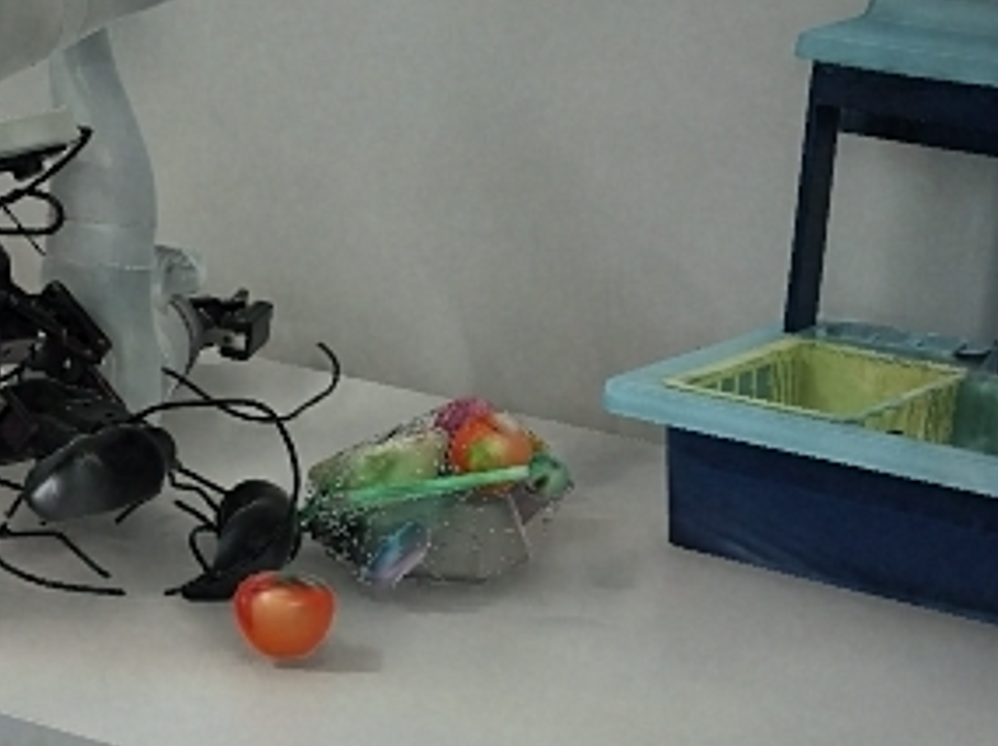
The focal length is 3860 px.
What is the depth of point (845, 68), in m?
2.49
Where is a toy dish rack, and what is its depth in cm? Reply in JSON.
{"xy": [898, 401], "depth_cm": 236.5}
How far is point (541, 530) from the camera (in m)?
2.44
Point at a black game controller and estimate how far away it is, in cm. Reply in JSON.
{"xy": [75, 439], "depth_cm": 228.2}
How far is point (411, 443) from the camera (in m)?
2.32
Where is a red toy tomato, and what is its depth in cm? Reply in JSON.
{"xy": [264, 607], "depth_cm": 213.1}
